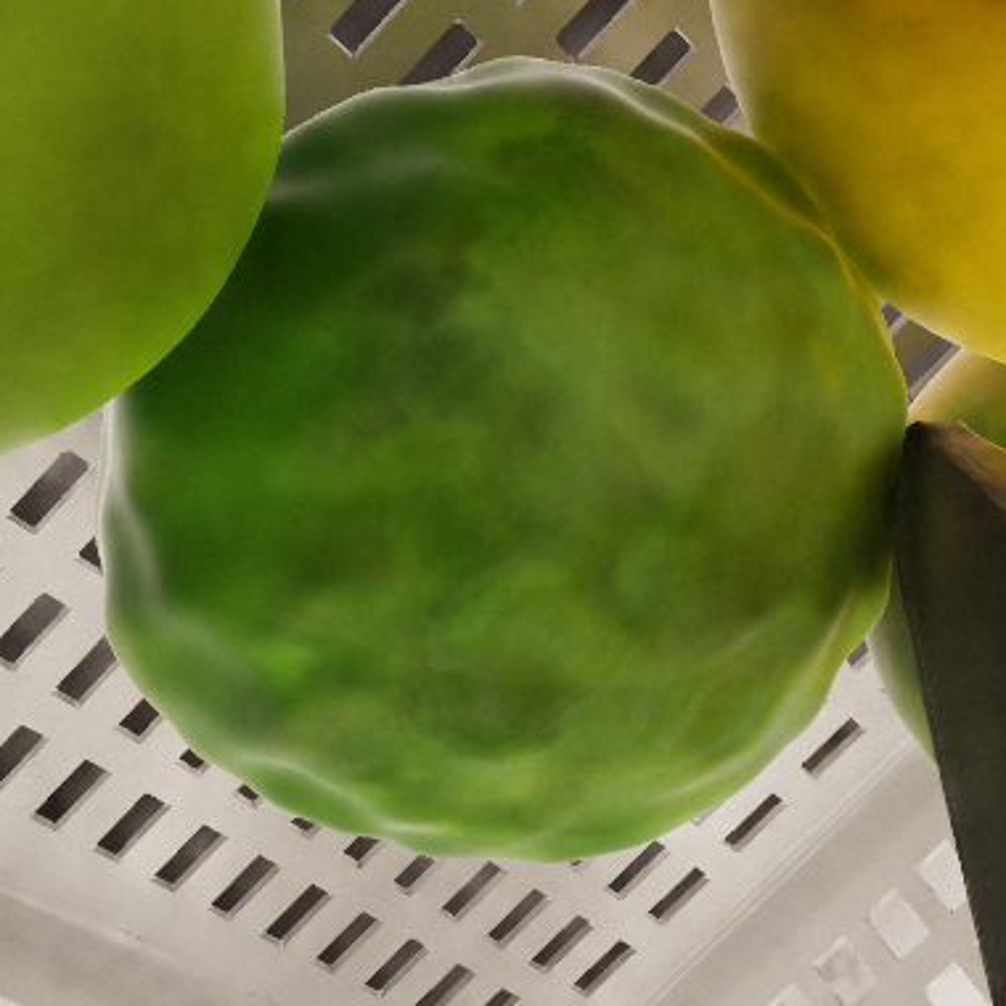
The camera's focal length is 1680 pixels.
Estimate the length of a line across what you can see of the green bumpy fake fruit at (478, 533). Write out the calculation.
Actual size ≈ 7.3 cm
Edges: (293, 815), (742, 135)
Size in the image = √((742 - 293)² + (815 - 135)²) = 815 px
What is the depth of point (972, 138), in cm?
13.0
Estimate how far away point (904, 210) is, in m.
0.139
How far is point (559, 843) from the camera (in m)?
0.149
